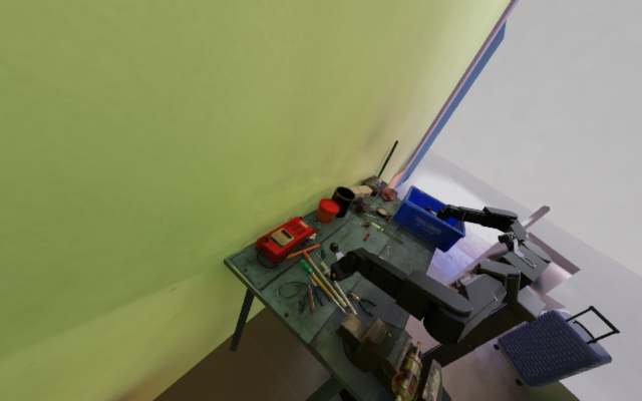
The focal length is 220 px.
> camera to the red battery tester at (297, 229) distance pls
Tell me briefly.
About 103.0 centimeters from the camera.
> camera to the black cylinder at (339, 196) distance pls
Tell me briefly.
About 124.0 centimeters from the camera.
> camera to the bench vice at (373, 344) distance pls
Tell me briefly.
About 64.4 centimeters from the camera.
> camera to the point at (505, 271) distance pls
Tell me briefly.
About 76.8 centimeters from the camera.
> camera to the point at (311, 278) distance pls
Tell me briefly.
About 91.0 centimeters from the camera.
